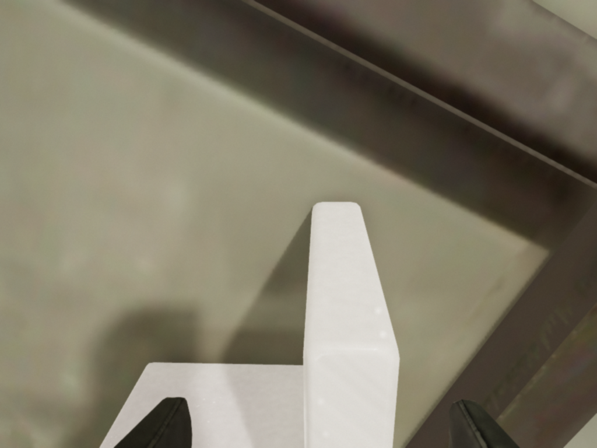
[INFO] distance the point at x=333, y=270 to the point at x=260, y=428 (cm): 8.0
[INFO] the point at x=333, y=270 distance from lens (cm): 10.5
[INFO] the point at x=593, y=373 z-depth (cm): 14.2
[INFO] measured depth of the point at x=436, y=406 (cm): 18.7
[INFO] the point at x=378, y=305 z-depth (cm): 9.0
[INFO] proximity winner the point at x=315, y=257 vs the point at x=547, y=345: point at x=315, y=257
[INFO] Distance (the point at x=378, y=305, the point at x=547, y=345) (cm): 8.9
